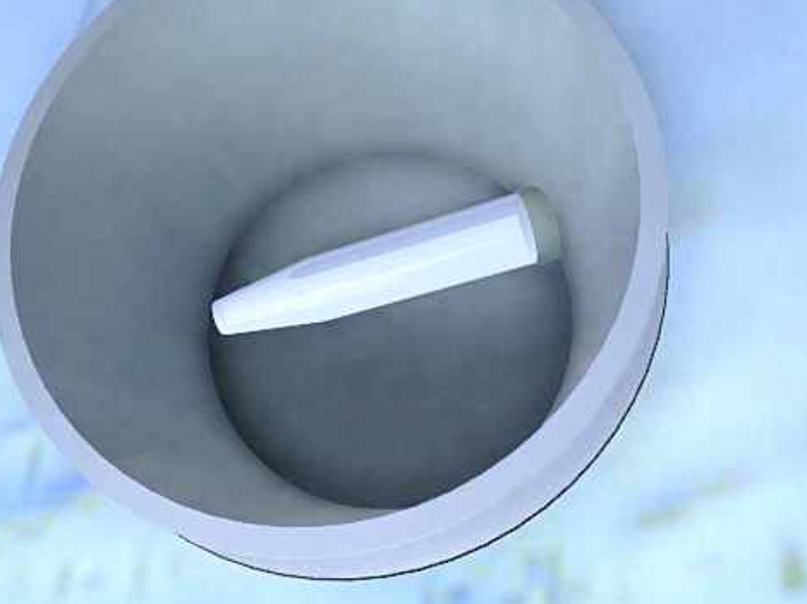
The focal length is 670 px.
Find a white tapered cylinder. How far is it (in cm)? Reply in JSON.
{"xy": [483, 230], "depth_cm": 8.7}
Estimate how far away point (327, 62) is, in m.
0.081
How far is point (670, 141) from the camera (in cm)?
9.8
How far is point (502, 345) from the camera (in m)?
0.093
